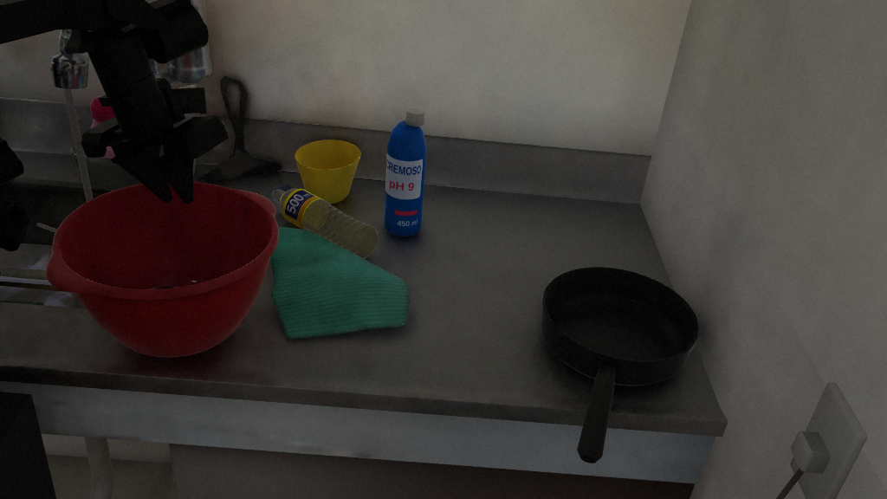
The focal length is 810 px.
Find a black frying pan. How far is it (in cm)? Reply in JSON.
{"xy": [662, 327], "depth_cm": 118.9}
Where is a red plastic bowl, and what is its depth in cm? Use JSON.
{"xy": [92, 254], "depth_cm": 106.2}
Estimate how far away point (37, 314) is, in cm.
108.9
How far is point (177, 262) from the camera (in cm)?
114.9
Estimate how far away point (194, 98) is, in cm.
96.2
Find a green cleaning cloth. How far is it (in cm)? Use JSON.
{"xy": [357, 299], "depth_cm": 113.2}
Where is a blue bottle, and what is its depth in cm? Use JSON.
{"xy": [405, 172], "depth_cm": 127.5}
